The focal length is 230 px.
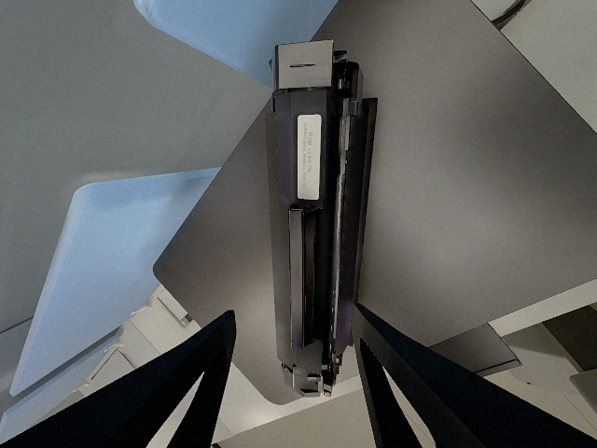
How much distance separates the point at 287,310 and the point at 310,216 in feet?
0.27

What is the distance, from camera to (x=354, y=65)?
0.14m

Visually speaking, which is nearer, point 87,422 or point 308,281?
point 87,422

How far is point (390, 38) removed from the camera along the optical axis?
15.9cm

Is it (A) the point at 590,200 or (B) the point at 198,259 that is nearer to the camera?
(A) the point at 590,200

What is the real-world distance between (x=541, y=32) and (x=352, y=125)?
0.38 meters

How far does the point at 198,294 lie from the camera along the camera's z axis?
0.31 meters

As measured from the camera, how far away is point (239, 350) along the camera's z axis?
315 mm

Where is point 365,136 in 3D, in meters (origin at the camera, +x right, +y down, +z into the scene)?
(0.049, -0.064, 0.170)

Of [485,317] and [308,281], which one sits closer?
[308,281]

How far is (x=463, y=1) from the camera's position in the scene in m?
0.14

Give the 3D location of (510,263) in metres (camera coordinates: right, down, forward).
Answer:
(0.161, 0.030, 0.175)

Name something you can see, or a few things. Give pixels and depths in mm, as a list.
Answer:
- black toner cartridge (306, 172): 139 mm

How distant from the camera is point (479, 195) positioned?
16.9 cm

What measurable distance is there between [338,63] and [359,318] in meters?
0.14

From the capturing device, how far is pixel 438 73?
156mm

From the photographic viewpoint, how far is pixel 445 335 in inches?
8.24

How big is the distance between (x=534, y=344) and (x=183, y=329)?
114.3 cm
